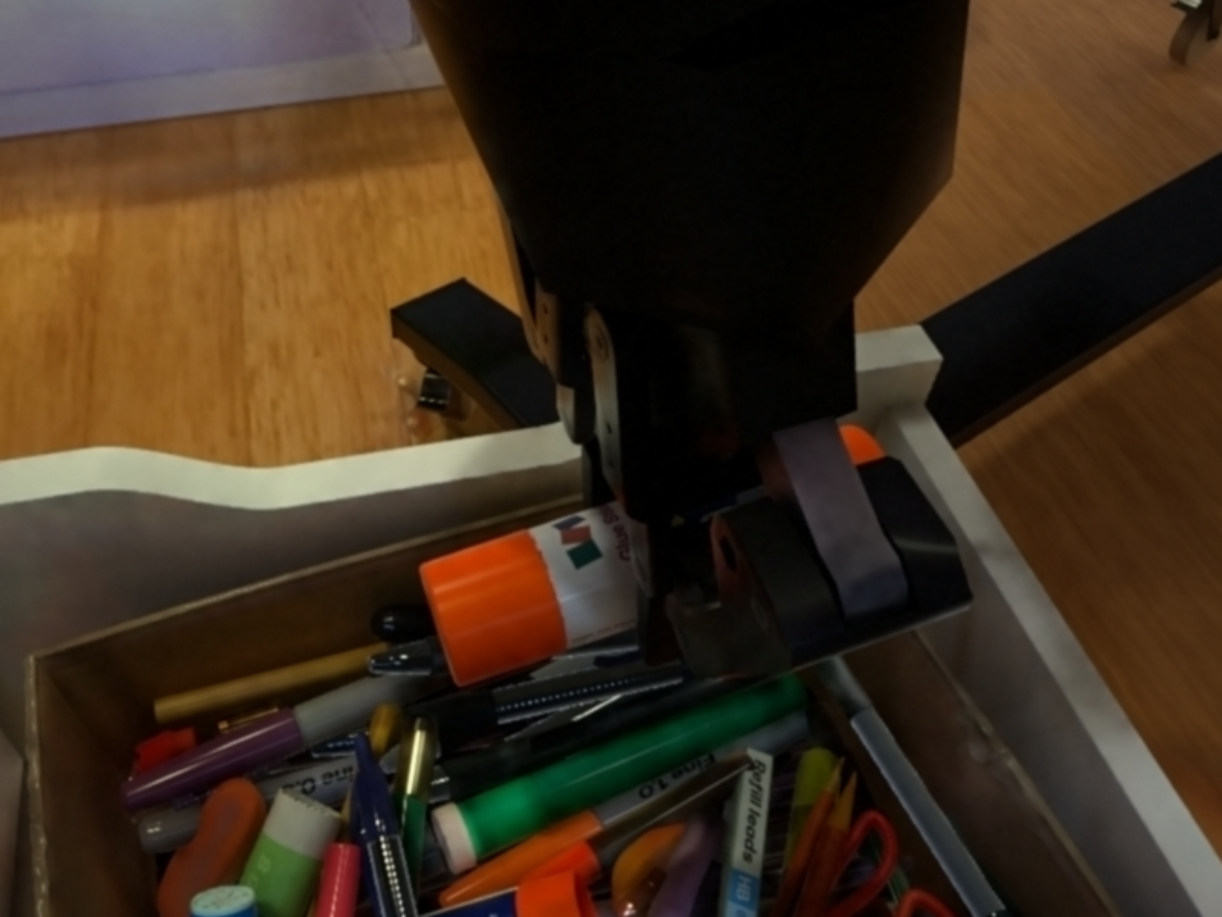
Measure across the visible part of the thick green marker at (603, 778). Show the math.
Real span ≈ 13.0 cm
Endpoints: (422, 846), (806, 704)
Span in the image = sqrt((806 - 422)^2 + (846 - 704)^2) = 409 px
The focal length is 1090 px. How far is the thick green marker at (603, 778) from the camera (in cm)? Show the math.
Distance from the camera = focal length * real span / span in the image = 1090 * 13.0 / 409 = 34.6 cm
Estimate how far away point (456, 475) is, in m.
0.325
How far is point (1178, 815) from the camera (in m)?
0.254
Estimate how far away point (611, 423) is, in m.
0.175
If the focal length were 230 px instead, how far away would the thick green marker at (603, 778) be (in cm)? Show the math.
Distance from the camera = focal length * real span / span in the image = 230 * 13.0 / 409 = 7.3 cm
